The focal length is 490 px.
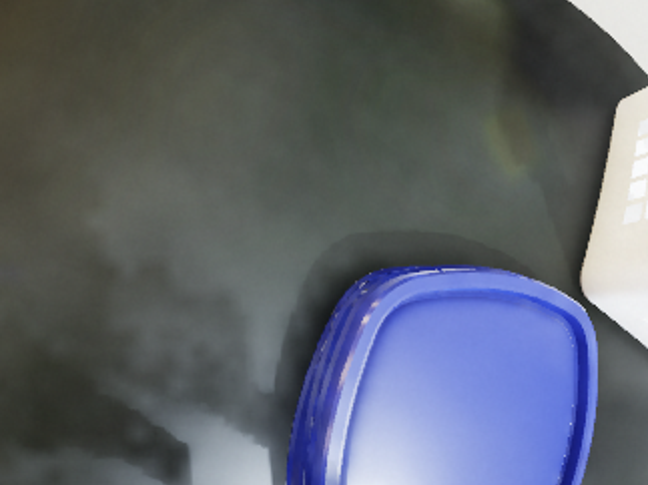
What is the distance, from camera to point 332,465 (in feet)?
0.602

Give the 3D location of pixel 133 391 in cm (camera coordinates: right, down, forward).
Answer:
(-7.9, 6.2, 18.7)

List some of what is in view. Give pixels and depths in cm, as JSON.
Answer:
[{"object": "blue-lidded container", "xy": [470, 415], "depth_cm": 22.0}]

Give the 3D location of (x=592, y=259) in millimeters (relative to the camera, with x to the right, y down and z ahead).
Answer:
(169, 12, 277)

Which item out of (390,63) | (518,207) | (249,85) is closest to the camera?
(249,85)

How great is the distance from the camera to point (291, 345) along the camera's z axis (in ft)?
0.704

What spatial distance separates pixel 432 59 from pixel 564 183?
0.121 metres

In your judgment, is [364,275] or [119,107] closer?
[119,107]

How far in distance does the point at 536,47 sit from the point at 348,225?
19.5 cm

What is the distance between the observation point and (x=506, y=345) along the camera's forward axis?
231mm

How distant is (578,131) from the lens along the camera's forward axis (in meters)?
0.304

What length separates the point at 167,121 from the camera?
201 mm

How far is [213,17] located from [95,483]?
21.7cm

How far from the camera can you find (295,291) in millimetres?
217

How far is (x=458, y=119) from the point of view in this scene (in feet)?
0.857

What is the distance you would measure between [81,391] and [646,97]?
38.2cm

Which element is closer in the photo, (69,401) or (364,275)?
(69,401)

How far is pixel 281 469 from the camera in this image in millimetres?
207
